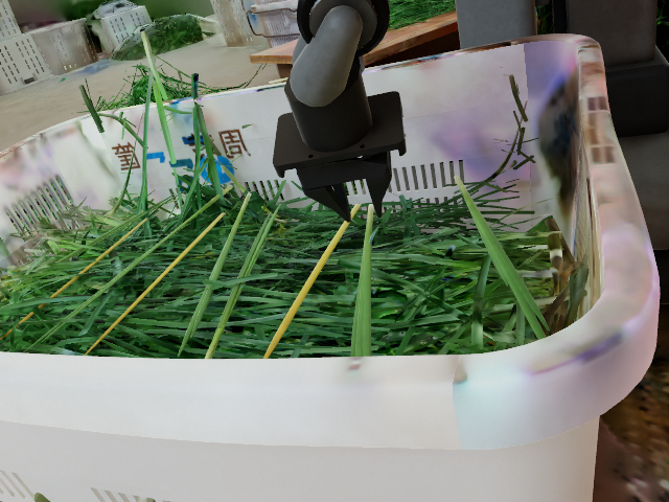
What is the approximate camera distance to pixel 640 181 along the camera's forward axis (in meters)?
0.633

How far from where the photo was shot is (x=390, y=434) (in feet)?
0.685

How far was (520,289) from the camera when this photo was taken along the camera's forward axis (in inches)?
15.67

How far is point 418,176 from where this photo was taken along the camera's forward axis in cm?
65.5

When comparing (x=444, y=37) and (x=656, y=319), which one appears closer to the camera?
(x=656, y=319)

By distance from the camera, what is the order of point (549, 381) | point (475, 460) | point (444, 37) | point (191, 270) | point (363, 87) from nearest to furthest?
point (549, 381) < point (475, 460) < point (363, 87) < point (191, 270) < point (444, 37)

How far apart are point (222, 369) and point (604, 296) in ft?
0.489

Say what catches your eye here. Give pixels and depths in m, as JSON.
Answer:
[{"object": "green stalk", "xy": [254, 249], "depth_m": 0.546}, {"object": "long yellow strip", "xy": [272, 345], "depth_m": 0.410}]

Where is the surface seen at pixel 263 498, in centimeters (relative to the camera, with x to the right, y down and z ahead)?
(-3.6, 12.6, 29.1)

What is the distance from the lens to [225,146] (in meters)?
0.715

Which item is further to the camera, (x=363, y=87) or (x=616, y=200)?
(x=363, y=87)

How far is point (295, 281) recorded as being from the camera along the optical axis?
1.671 feet

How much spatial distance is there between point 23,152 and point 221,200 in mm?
260

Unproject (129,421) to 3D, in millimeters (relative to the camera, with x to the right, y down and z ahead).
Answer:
(-89, 74, 247)

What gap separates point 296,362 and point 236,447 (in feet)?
0.248

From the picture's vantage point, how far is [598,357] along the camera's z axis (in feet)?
0.621

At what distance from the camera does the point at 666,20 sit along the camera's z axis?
1.237 metres

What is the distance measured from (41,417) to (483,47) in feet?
1.663
